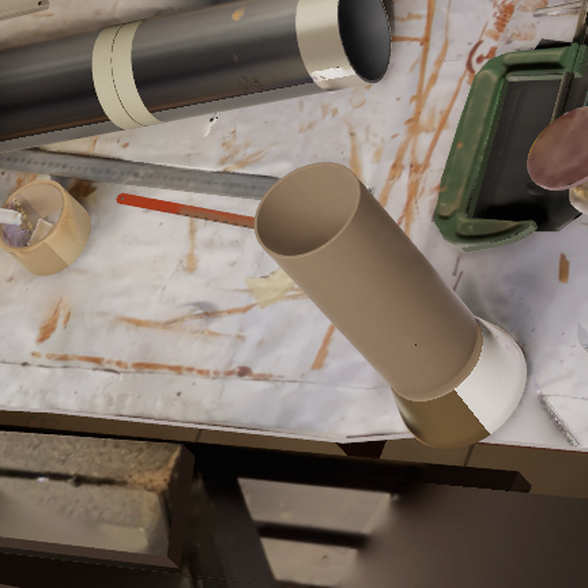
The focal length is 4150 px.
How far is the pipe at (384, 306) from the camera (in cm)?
370.9
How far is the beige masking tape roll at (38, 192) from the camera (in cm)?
419.9
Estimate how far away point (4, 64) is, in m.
4.264
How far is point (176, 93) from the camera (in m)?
4.156
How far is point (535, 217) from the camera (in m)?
3.906
